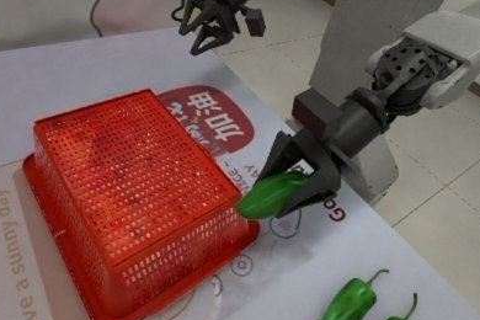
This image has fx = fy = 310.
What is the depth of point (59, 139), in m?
0.44
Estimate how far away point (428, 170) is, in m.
1.78
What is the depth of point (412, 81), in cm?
33.1
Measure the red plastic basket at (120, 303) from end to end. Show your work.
True size ≈ 32.3 cm
Endpoints: (91, 104), (185, 293)
Apparent size = sqrt((185 - 91)^2 + (293 - 104)^2) = 211 px
